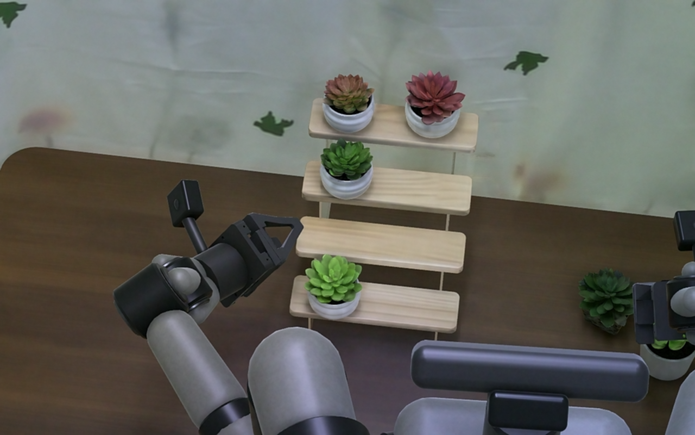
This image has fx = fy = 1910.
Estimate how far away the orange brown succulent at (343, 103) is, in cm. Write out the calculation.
Real size ≈ 6.1 cm
Edges: (322, 103), (374, 103)
Apparent size = 374 - 322 = 52 px
Distance from the camera = focal length × real size / apparent size = 1910 × 6.1 / 52 = 224.1 cm
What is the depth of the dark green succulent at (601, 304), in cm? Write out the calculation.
Real size ≈ 7.2 cm
Edges: (592, 324), (618, 271)
Apparent size = √((618 - 592)² + (324 - 271)²) = 59 px
Distance from the camera = focal length × real size / apparent size = 1910 × 7.2 / 59 = 233.1 cm
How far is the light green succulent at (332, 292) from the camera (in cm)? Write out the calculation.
Real size ≈ 7.4 cm
Edges: (330, 319), (335, 256)
Apparent size = √((335 - 330)² + (319 - 256)²) = 63 px
Distance from the camera = focal length × real size / apparent size = 1910 × 7.4 / 63 = 224.3 cm
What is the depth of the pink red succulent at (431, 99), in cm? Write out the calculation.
Real size ≈ 7.7 cm
Edges: (422, 135), (439, 72)
Apparent size = √((439 - 422)² + (135 - 72)²) = 65 px
Distance from the camera = focal length × real size / apparent size = 1910 × 7.7 / 65 = 226.3 cm
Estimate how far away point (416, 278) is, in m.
2.360
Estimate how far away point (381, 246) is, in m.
2.263
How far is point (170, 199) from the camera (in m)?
2.163
